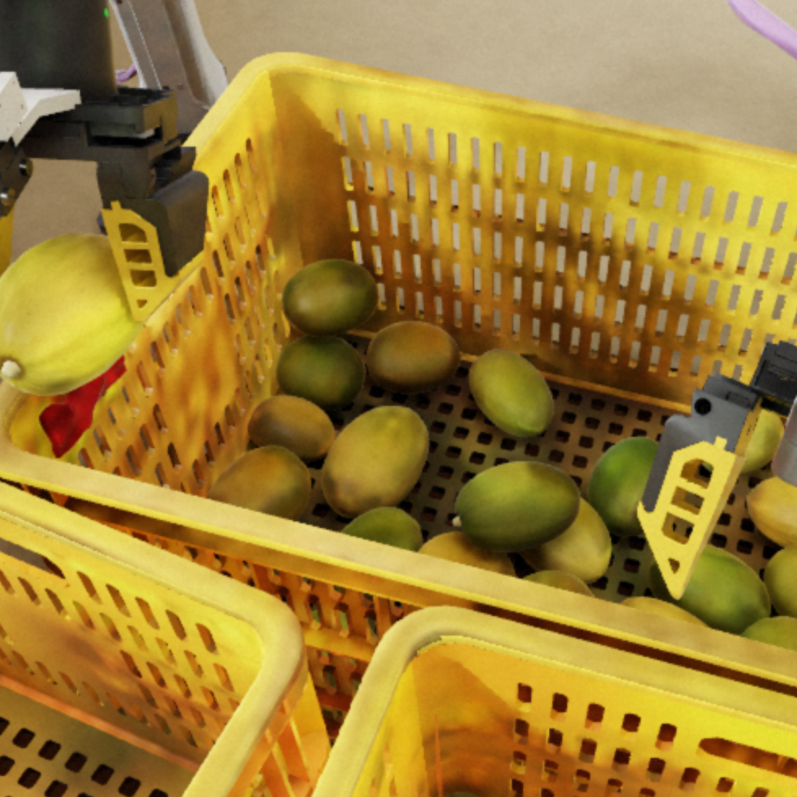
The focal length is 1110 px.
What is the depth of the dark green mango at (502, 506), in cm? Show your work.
Physical size ≈ 8.1 cm
Opposite edges: (455, 506), (579, 506)
Size in pixels = 579 - 455 = 124 px
Distance = focal length * physical size / size in pixels = 1110 * 8.1 / 124 = 72.5 cm
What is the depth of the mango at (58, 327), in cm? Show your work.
Physical size ≈ 6.3 cm
Opposite edges: (26, 251), (82, 384)
Size in pixels = sqrt((82 - 26)^2 + (384 - 251)^2) = 144 px
Distance = focal length * physical size / size in pixels = 1110 * 6.3 / 144 = 48.6 cm
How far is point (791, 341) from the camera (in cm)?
93.3
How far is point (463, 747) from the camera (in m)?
0.560
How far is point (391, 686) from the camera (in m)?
0.450
